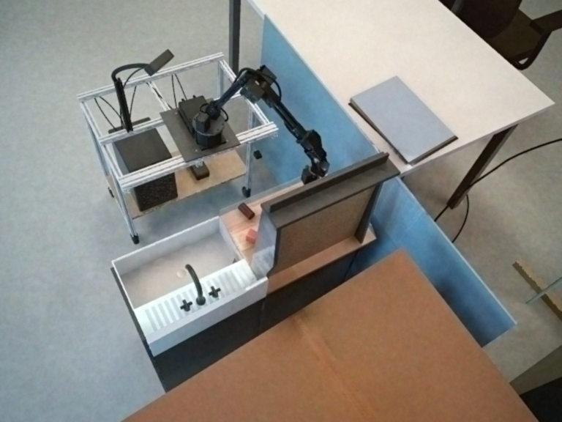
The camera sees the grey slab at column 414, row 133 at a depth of 1.5m.
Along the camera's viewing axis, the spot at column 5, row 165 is 2.1m out.
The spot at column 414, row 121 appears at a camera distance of 1.5m.
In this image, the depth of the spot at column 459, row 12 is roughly 2.1m.
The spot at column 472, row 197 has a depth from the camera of 2.3m.
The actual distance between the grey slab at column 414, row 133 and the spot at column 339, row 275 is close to 0.5m.
